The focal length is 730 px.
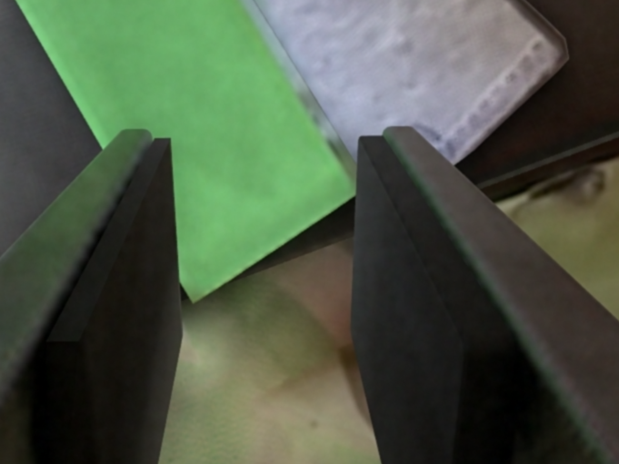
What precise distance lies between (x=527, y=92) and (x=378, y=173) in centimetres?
6.9

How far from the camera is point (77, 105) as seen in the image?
0.132 meters

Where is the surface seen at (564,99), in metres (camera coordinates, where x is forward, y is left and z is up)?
(0.142, -0.048, 0.025)

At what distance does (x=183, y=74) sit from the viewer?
0.438ft

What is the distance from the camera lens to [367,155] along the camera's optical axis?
8.3 centimetres

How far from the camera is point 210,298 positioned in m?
0.136

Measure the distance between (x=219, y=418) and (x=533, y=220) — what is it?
70 mm

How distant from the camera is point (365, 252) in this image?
85 millimetres

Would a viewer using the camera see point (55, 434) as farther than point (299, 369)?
No

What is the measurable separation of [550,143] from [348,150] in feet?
0.127

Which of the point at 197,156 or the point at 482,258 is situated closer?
the point at 482,258

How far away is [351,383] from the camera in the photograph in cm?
13.6

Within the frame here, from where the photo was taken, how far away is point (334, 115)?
0.445 feet

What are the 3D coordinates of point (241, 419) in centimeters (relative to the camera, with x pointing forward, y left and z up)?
(13.4, 1.3, -3.5)

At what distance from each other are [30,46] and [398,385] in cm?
10.5

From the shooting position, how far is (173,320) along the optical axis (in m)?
0.089

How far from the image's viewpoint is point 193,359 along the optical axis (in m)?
0.135

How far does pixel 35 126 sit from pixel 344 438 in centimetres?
8.3

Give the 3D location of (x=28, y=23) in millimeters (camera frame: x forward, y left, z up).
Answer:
(136, 53, 40)

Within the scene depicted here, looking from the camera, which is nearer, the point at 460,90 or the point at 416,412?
the point at 416,412
